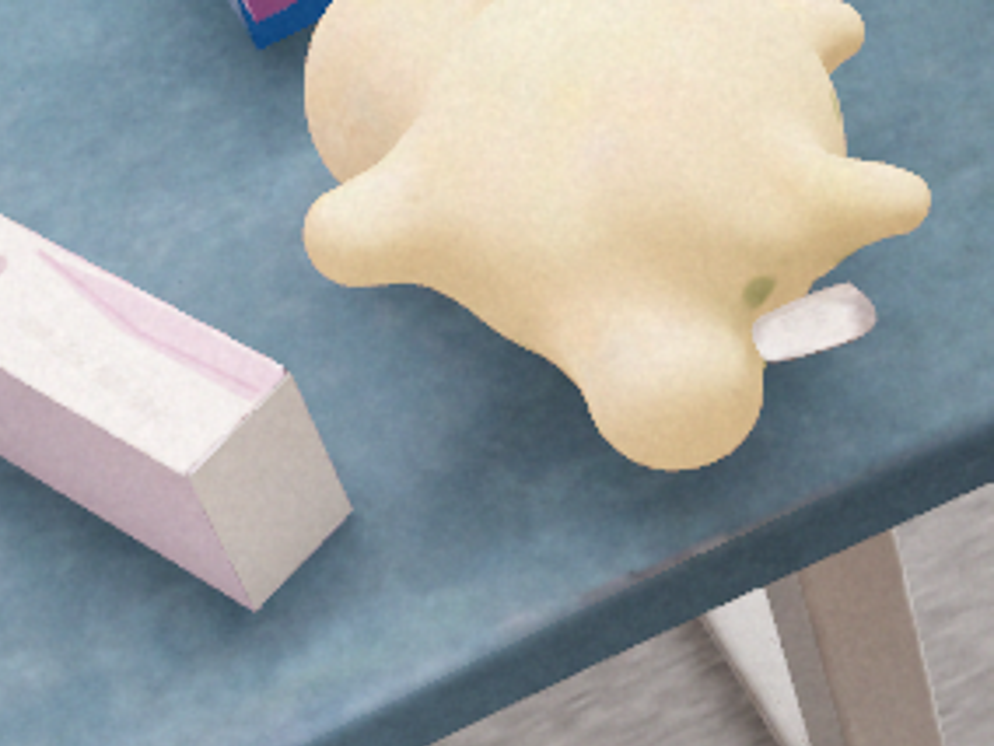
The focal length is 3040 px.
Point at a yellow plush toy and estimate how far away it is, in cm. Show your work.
Location: (596, 166)
Endpoints: (305, 234), (906, 234)
Size in pixels = 906 - 305 = 601 px
Real size: about 16.0 cm
Depth = focal length * real size / size in pixels = 3040 * 16.0 / 601 = 80.9 cm
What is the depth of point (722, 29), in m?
0.817
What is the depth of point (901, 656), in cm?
148.5
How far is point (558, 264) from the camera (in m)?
0.824
